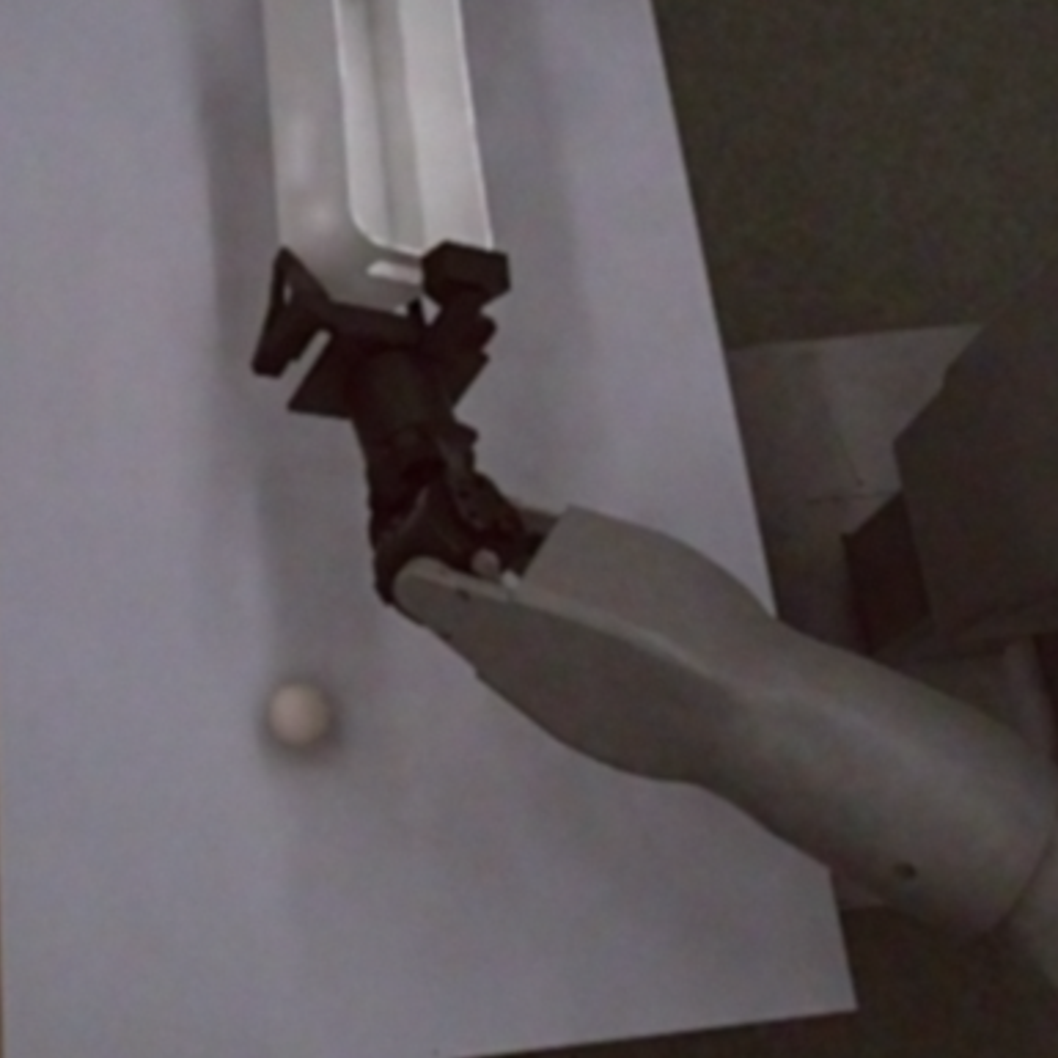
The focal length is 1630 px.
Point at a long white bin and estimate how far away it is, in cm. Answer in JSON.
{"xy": [361, 56], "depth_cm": 108.4}
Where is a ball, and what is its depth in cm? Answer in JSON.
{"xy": [287, 710], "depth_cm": 97.7}
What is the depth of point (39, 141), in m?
1.153
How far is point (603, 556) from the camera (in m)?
0.827
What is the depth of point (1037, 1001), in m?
1.558
